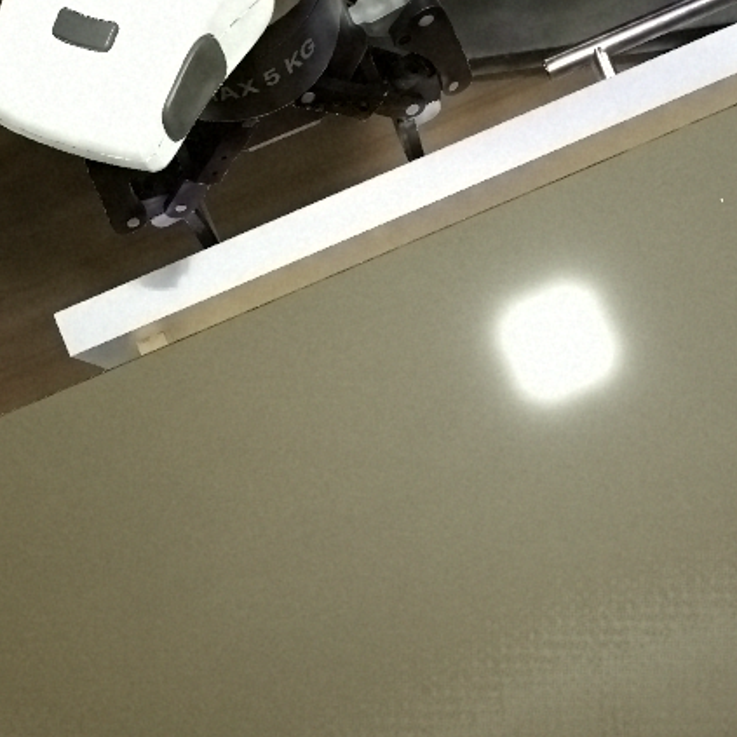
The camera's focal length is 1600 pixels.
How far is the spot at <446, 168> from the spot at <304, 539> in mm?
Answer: around 164 millimetres
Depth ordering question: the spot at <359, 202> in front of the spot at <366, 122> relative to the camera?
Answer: yes
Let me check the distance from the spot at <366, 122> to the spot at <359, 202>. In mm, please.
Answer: around 924 millimetres
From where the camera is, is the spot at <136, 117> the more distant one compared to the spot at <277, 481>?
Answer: no
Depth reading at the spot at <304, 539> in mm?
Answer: around 595 millimetres
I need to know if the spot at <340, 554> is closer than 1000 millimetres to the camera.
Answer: yes
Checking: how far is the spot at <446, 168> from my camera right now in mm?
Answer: around 648 millimetres
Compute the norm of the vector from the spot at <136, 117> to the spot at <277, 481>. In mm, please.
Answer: around 177 millimetres
